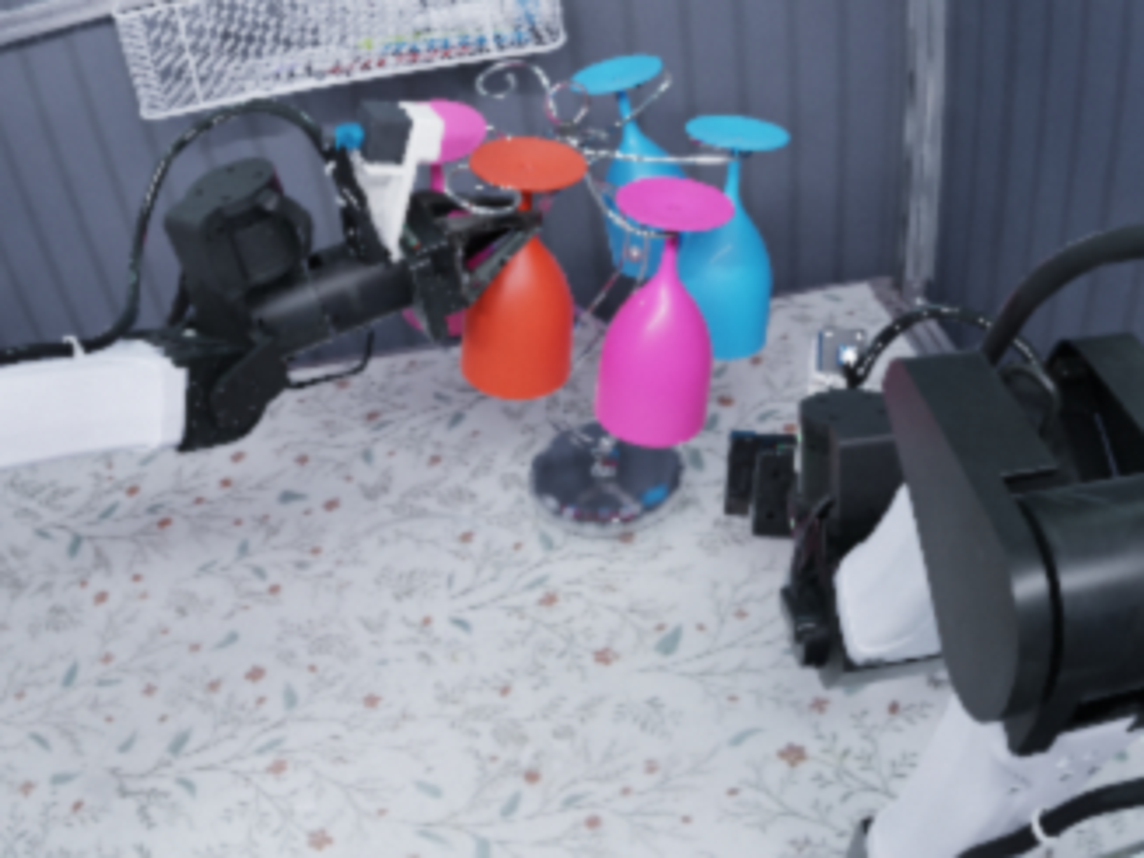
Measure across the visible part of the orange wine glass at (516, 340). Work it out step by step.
Actual span ≈ 10.3 cm
Edges: (516, 255), (516, 399)
Span in pixels = 399 − 255 = 144 px
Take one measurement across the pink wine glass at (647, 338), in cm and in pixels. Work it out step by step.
Actual span ≈ 7.3 cm
Edges: (605, 333), (713, 348)
Span in pixels = √((713 − 605)² + (348 − 333)²) = 109 px
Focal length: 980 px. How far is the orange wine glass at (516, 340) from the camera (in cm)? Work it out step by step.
Distance from the camera = focal length × actual span / span in pixels = 980 × 10.3 / 144 = 70.1 cm
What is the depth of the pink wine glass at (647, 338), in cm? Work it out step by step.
Distance from the camera = focal length × actual span / span in pixels = 980 × 7.3 / 109 = 65.6 cm
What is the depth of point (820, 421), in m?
0.498
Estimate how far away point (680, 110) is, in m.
0.982
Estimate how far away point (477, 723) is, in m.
0.683
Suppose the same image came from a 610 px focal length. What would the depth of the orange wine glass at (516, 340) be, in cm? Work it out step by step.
Distance from the camera = focal length × actual span / span in pixels = 610 × 10.3 / 144 = 43.6 cm
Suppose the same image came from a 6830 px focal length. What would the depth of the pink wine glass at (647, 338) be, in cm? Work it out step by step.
Distance from the camera = focal length × actual span / span in pixels = 6830 × 7.3 / 109 = 457.4 cm
